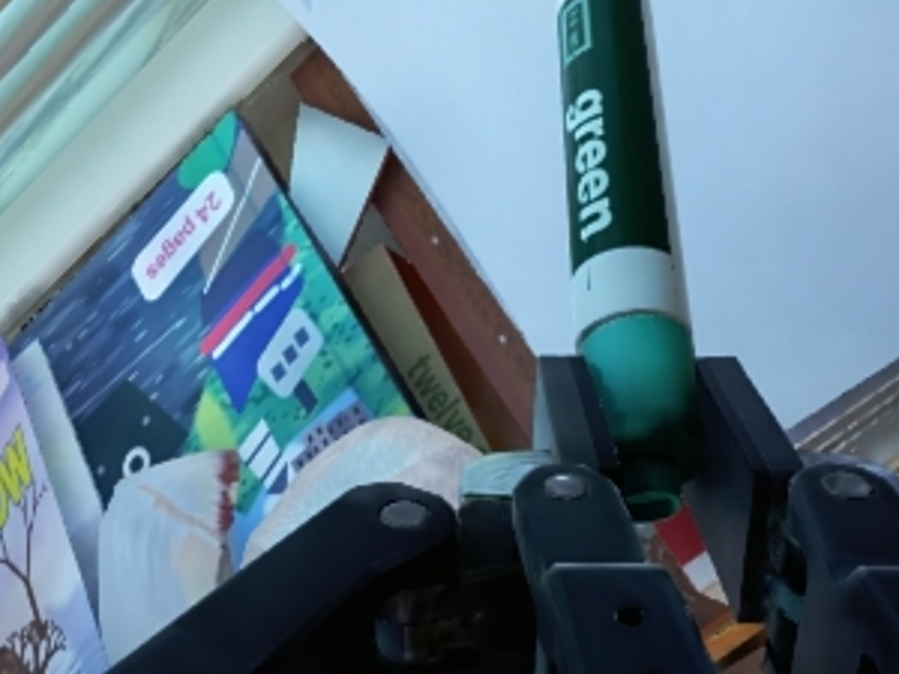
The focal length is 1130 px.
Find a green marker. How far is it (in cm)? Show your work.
Position in the image: (612, 283)
Opposite edges: (563, 142), (667, 129)
Apparent size = √((667 - 563)² + (142 - 129)²) = 105 px
True size ≈ 1.7 cm
Depth = focal length · true size / apparent size = 1130 · 1.7 / 105 = 18.3 cm
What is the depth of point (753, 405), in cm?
14.9
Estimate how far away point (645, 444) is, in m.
0.154
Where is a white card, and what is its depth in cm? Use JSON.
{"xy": [337, 181], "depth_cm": 41.3}
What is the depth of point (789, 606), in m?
0.130
